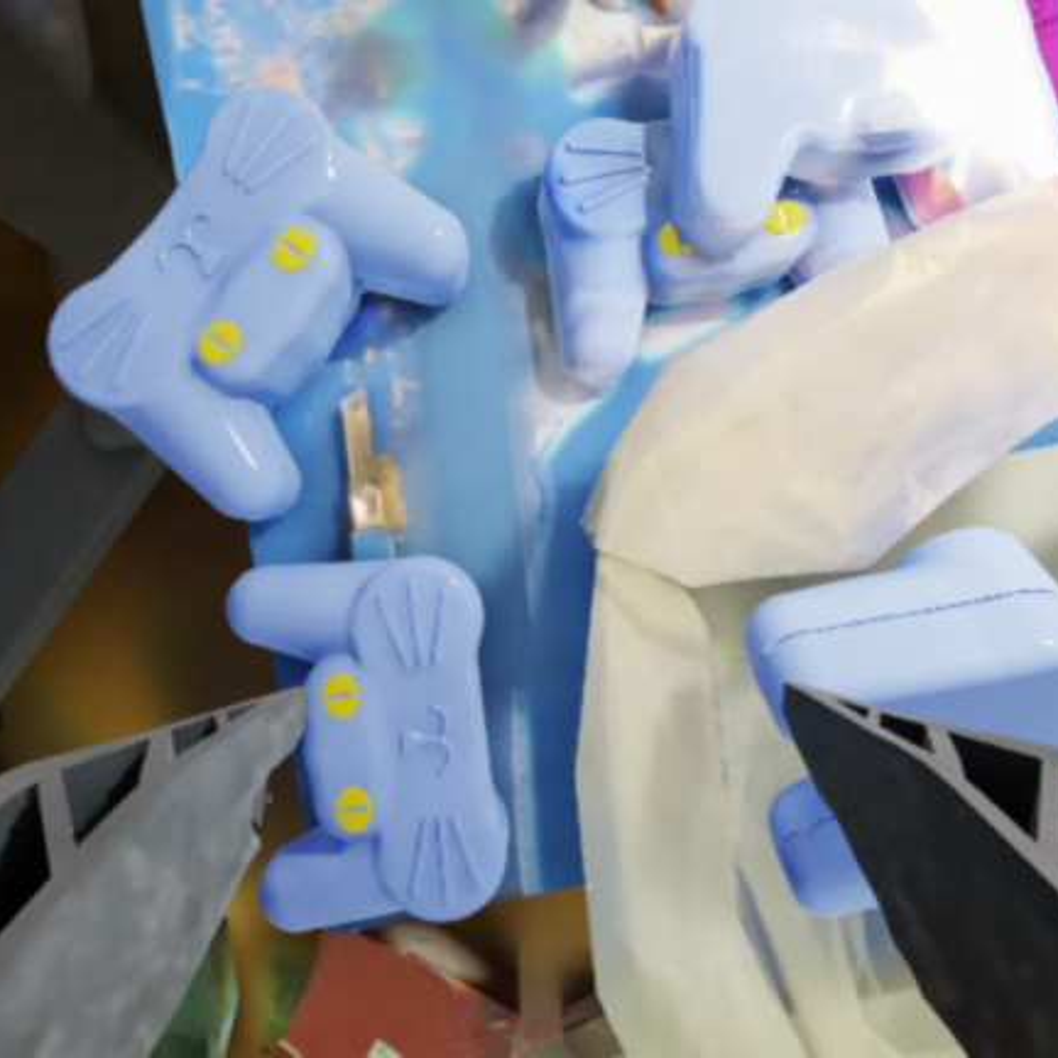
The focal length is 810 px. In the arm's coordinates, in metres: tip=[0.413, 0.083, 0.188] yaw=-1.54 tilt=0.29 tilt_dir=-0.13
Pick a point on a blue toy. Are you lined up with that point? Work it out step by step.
Blue toy: pixel (424, 723)
Spot straight below the gripper: (517, 601)
Gap right in the image ≈ -0.031 m
Gap up in the image ≈ -0.036 m
Image right, in the arm's axes = (cos(yaw), sin(yaw)) = (cos(-1.54), sin(-1.54)) = (0.031, -1.000)
Image up, in the arm's axes = (-sin(yaw), cos(yaw)) = (1.000, 0.031)
Move = gap right · image right + gap up · image up = -0.031 · (0.031, -1.000) + (-0.036) · (1.000, 0.031) = (-0.037, 0.030) m
Target = tip + move = (0.413, 0.083) + (-0.037, 0.030) = (0.376, 0.113) m
Distance to move = √((-0.037)² + 0.030²) = 0.048 m
Lined up (within 0.02 m)? 0.048 ≥ 0.02, so no
